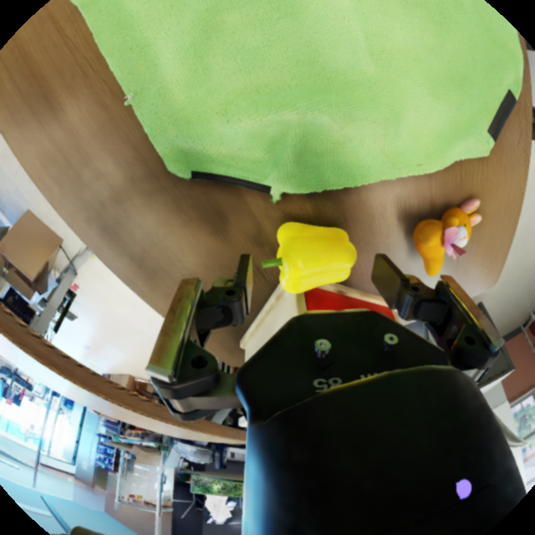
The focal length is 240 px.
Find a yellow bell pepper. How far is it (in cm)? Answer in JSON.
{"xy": [316, 265], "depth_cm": 15.2}
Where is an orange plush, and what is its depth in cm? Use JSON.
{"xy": [430, 247], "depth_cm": 16.1}
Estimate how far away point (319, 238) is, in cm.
15.9
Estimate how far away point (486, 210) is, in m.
0.159
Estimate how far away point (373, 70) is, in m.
0.094
